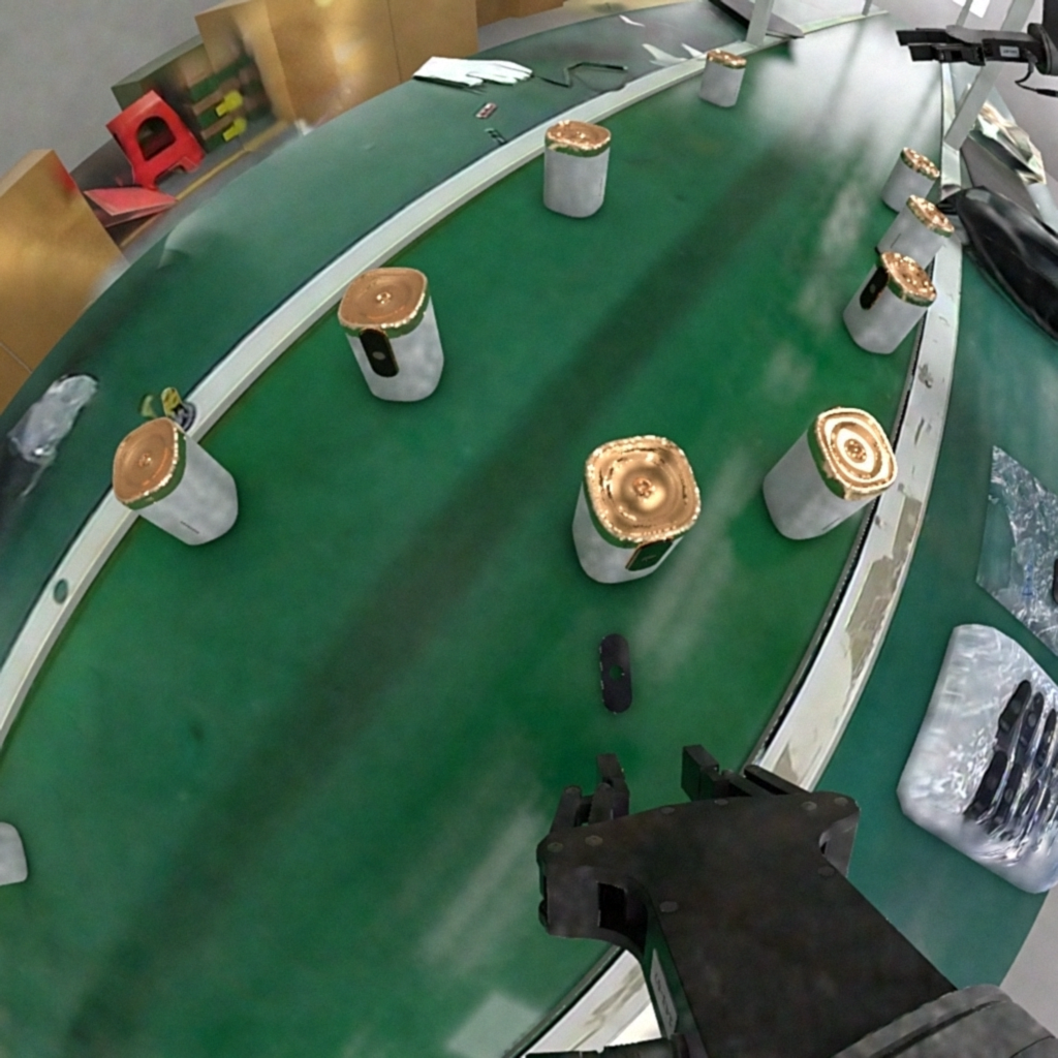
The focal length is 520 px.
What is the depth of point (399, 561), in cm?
28.6
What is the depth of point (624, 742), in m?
0.25
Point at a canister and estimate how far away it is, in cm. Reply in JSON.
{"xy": [650, 499], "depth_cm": 22.1}
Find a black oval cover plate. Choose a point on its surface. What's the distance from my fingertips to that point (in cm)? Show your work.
Where the fingertips would meet: pixel (650, 773), depth ~ 17.4 cm
Black oval cover plate: pixel (611, 656), depth ~ 26.4 cm
Forward = object depth - fingertip depth = 26.4 - 17.4 = 9.0 cm
Right of the fingertips ~ -0.2 cm
Down from the fingertips ~ -2.4 cm
Straight-line distance = sqrt(forward**2 + right**2 + down**2) = sqrt(9.0**2 + (-0.2)**2 + (-2.4)**2) = 9.3 cm
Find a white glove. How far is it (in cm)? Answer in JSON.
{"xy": [452, 74], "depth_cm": 50.6}
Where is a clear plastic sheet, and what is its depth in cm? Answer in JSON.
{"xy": [1015, 522], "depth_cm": 28.0}
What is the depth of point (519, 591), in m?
0.28
